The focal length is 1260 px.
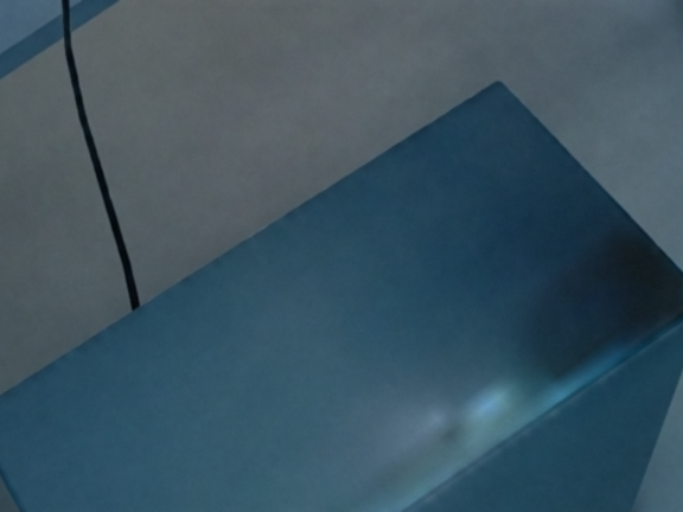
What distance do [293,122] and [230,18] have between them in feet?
0.589

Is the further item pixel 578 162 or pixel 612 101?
pixel 612 101

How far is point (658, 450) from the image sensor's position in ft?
4.132

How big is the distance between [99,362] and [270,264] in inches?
5.17

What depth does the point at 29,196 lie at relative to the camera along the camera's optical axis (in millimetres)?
1473

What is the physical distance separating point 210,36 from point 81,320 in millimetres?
400

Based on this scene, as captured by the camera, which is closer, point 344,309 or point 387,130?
point 344,309

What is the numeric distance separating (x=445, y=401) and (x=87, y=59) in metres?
0.916

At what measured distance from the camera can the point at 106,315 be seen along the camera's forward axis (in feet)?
4.562

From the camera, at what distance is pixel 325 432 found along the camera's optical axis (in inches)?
31.21

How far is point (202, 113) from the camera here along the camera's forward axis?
1502 millimetres

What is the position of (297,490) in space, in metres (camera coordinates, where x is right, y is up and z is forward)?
(-0.027, -0.144, 0.777)

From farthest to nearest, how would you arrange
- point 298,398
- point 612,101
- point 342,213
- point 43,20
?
1. point 612,101
2. point 43,20
3. point 342,213
4. point 298,398

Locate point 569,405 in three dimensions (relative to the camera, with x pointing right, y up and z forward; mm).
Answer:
(144, -95, 803)

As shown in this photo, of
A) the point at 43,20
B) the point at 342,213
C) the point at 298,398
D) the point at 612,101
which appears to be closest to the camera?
the point at 298,398

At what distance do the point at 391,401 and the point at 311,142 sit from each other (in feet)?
2.325

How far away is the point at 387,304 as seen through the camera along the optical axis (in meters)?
0.829

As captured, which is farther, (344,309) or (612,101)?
(612,101)

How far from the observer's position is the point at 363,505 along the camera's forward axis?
769 mm

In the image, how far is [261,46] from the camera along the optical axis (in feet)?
5.047

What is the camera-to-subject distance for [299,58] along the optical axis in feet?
5.000

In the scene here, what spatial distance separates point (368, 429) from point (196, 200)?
2.306ft

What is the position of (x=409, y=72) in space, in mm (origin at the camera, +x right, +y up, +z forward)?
(81, 217, 1498)
